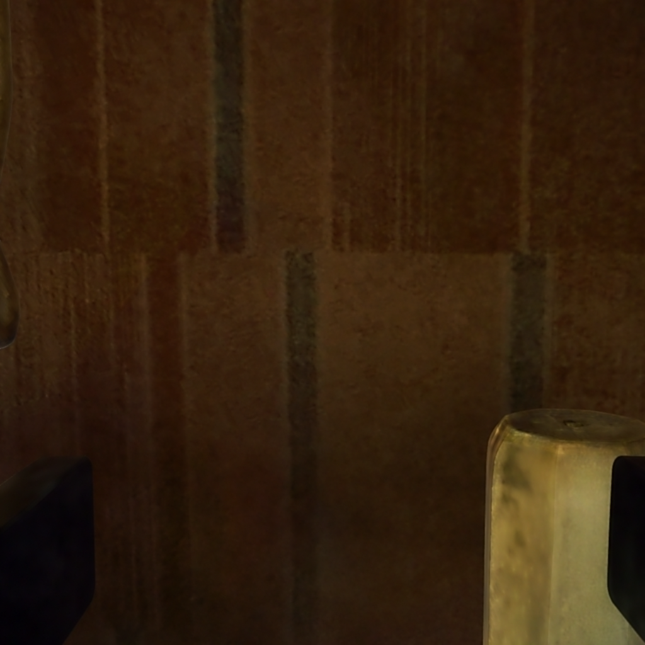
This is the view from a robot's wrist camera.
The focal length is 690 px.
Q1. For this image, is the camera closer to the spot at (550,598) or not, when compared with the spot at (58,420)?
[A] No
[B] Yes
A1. [B]

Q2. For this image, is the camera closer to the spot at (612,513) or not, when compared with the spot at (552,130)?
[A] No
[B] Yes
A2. [B]

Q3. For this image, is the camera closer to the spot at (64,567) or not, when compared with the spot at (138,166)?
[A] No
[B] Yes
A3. [B]

